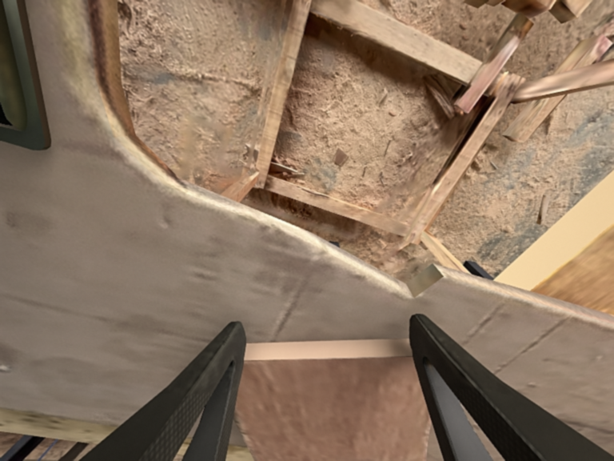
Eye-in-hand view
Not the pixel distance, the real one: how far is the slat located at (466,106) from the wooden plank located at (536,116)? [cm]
21.1 cm

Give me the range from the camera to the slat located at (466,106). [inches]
25.8 in

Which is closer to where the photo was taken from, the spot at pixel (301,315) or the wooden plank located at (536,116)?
The spot at pixel (301,315)

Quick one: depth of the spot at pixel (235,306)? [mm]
95 mm

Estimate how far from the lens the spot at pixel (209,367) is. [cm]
6.9 cm

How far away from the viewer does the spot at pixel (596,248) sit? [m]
0.116 m

